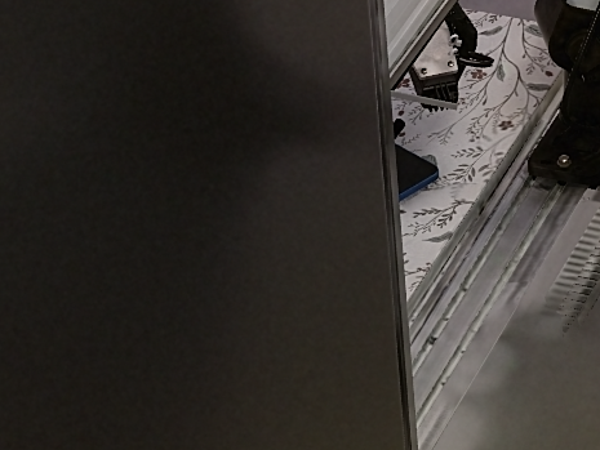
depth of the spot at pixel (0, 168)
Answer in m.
1.89 m, roughly.
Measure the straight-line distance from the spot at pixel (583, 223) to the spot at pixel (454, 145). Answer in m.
approx 0.19 m
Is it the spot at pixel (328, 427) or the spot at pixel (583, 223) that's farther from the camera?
The spot at pixel (583, 223) is the more distant one.
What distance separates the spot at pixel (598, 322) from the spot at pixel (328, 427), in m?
About 0.91 m, straight-line.
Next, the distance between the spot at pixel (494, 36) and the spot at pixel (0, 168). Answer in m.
About 1.34 m.
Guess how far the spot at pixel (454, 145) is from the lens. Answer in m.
I'd estimate 3.03 m.
